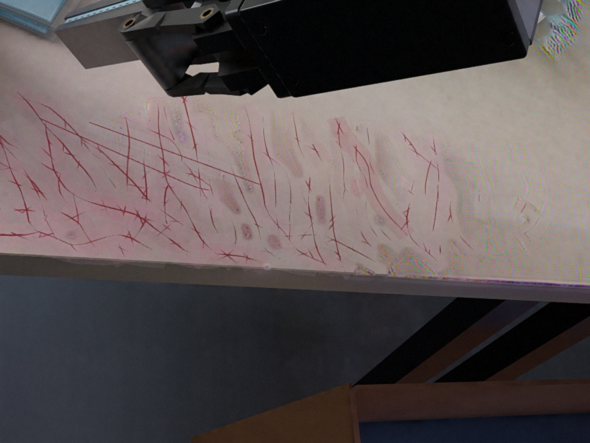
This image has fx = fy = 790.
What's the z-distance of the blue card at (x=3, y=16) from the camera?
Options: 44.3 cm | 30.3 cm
44.3 cm
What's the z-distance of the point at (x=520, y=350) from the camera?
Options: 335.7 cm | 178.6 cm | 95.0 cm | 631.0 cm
95.0 cm
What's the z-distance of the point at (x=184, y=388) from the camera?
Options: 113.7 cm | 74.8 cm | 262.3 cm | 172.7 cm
113.7 cm
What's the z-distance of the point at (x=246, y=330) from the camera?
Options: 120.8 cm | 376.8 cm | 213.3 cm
120.8 cm
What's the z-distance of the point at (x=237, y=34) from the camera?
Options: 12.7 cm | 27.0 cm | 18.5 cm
27.0 cm
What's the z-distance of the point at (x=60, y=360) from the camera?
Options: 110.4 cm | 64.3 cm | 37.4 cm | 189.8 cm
110.4 cm
